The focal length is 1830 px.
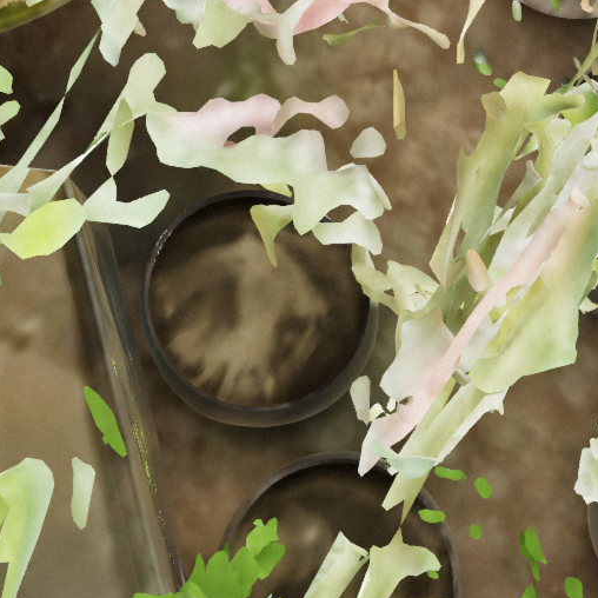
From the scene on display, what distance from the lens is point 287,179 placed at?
1.316ft

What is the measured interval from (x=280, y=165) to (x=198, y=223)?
1.648ft

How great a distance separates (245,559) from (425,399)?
0.781 feet

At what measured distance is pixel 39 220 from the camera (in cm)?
38.3

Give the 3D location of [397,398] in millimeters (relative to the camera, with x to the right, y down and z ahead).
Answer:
(23, 23, 424)

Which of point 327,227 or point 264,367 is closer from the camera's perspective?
point 327,227

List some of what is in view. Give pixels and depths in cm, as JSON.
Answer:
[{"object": "plant", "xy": [535, 304], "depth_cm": 39.8}]

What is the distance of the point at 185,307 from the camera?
897 millimetres

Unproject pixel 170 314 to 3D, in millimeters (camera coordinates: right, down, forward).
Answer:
(-63, 8, 898)

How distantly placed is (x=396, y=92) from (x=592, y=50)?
0.06 metres

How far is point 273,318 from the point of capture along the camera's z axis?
89.4 cm

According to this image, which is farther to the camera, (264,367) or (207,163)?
(264,367)

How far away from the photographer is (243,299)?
895 mm

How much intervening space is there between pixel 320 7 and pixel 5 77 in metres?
0.09

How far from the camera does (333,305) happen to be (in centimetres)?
89.7

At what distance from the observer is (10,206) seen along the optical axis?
1.383 ft

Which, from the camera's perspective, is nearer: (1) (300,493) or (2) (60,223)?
(2) (60,223)

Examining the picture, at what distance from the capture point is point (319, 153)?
16.34 inches
